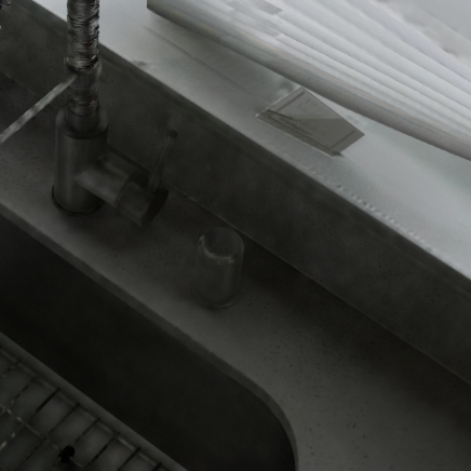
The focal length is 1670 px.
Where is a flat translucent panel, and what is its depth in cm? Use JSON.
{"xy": [309, 125], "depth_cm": 146.2}
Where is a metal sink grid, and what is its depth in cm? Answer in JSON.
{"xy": [65, 458], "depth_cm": 168.1}
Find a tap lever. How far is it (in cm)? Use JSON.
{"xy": [140, 192], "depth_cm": 153.2}
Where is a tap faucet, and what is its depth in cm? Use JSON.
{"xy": [89, 186], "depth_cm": 155.4}
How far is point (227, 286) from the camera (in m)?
1.524
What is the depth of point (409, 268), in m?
1.464
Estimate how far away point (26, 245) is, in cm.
162.9
